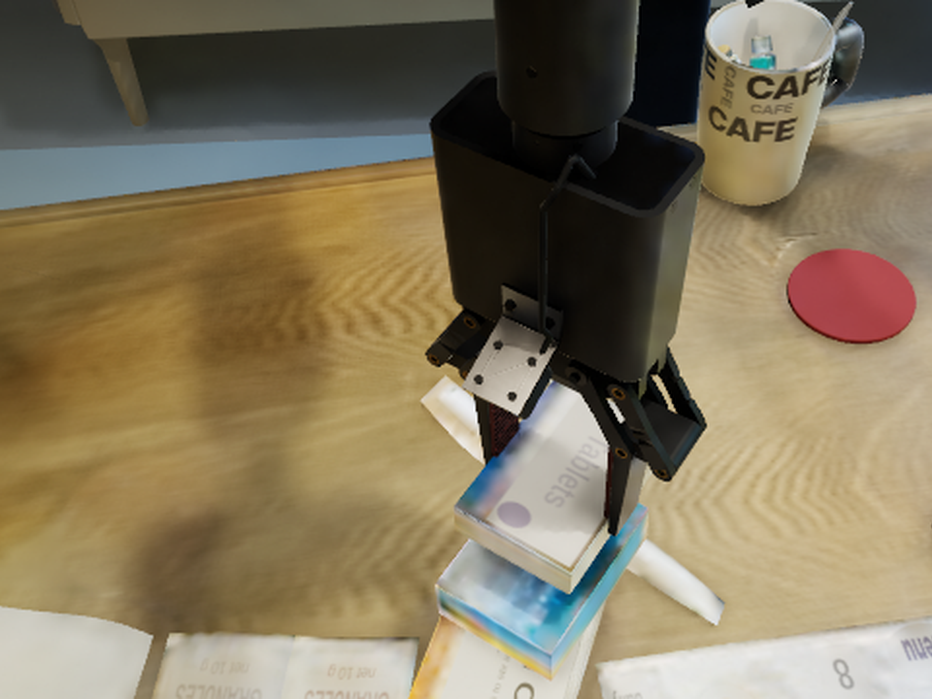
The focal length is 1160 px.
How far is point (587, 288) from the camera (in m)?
0.430
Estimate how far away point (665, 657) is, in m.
0.655
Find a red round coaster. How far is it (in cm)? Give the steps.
Position in the image: (847, 282)
Edge pixels: (786, 296), (915, 296)
Apparent size = 915 - 786 = 129 px
True size ≈ 9.0 cm
Distance = focal length * true size / apparent size = 1160 * 9.0 / 129 = 80.9 cm
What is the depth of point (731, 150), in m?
0.849
